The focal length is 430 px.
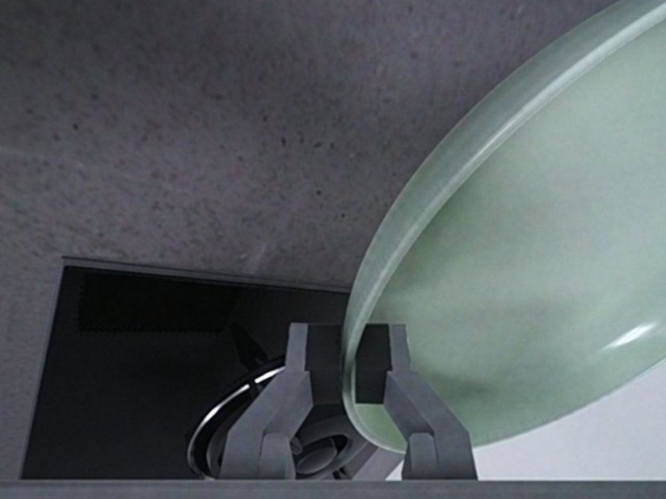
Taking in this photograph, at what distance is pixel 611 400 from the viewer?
1.518 feet

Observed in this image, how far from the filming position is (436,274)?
0.143m

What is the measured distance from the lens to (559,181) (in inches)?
5.24

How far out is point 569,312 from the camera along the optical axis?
0.193 metres

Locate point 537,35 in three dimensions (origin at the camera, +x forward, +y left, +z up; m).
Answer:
(0.281, -0.131, 0.137)

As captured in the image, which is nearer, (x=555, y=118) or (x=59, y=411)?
(x=555, y=118)

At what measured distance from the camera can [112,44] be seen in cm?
19.7

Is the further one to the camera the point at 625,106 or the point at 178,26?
the point at 178,26

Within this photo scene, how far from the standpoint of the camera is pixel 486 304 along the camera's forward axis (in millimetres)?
166

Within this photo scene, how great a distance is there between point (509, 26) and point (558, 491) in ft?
0.889

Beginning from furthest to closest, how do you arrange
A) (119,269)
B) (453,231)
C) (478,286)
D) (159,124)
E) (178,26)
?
(119,269) → (159,124) → (178,26) → (478,286) → (453,231)

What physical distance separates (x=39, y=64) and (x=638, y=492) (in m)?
0.247

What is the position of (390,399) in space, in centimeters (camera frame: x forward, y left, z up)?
(11.4, -1.6, -4.0)

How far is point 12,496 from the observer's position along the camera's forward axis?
0.082 metres

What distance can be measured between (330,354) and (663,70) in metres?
0.118

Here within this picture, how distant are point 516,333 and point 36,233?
24.5 centimetres

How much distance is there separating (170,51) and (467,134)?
17.0 centimetres

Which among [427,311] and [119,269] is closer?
[427,311]

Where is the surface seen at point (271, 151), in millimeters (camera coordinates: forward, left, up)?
(258, 36, 57)

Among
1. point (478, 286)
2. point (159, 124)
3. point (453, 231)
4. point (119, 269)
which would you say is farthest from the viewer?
point (119, 269)

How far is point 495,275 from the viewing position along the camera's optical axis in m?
0.155

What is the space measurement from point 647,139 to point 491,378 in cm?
12.5

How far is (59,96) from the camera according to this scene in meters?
0.201
